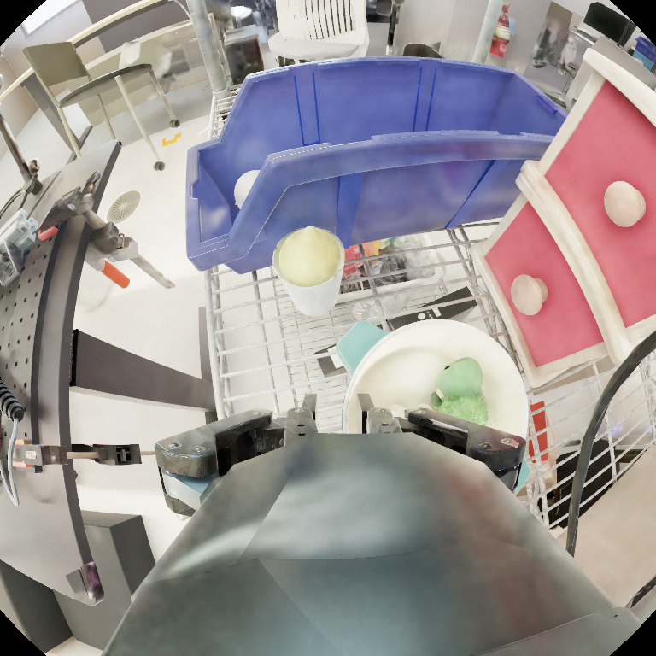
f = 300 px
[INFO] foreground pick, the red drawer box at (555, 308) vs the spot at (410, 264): red drawer box at (555, 308)
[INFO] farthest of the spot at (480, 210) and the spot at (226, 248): spot at (480, 210)
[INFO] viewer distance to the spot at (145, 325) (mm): 1015
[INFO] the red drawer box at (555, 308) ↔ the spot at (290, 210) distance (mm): 209
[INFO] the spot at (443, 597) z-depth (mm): 14
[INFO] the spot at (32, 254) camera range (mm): 237
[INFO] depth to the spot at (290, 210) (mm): 187
